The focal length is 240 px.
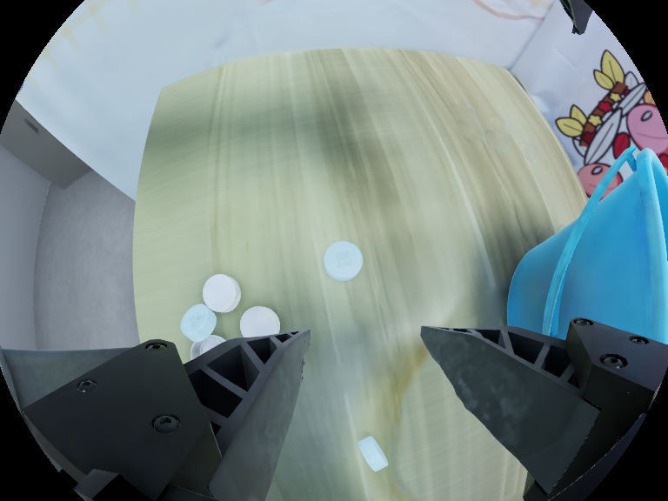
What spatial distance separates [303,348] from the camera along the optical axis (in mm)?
78

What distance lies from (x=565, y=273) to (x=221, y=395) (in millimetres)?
188

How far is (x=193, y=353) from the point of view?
0.17m

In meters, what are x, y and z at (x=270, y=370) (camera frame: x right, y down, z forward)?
(-0.013, 0.024, 0.043)

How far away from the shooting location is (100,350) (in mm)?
158

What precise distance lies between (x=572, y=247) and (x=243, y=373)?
0.18 meters

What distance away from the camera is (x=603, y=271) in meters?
0.08

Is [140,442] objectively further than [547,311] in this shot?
No

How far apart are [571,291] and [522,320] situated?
68 mm

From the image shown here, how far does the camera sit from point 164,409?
1.9cm

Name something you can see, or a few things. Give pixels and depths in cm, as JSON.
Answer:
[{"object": "light blue bottle cap", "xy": [203, 325], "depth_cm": 16.9}]

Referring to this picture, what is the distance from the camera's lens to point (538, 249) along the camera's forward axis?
0.18m

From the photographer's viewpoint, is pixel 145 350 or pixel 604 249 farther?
pixel 604 249

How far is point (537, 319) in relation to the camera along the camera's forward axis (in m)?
0.15

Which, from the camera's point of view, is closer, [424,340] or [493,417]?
[493,417]

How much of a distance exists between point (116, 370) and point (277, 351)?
36mm

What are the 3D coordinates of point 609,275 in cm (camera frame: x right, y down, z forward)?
(16.5, 1.5, 7.7)

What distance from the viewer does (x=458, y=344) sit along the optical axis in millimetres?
65
